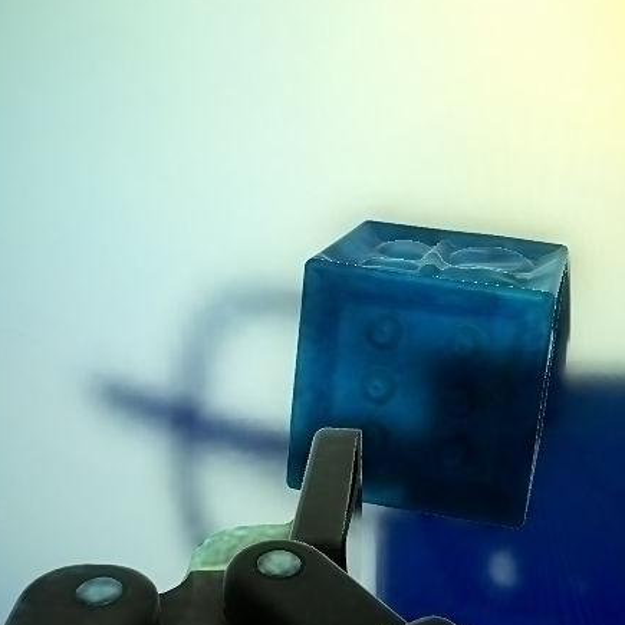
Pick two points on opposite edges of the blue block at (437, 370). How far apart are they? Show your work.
True span ≈ 5.5 cm
Endpoints: (297, 350), (547, 387)
Apparent span = √((547 − 297)² + (387 − 350)²) = 253 px
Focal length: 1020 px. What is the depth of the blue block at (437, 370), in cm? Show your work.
Distance from the camera = focal length × true span / apparent span = 1020 × 5.5 / 253 = 22.2 cm
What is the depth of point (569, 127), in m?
0.255
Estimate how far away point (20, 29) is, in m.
0.279
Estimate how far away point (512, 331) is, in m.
0.219
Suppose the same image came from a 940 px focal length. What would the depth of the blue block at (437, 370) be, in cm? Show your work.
Distance from the camera = focal length × true span / apparent span = 940 × 5.5 / 253 = 20.4 cm
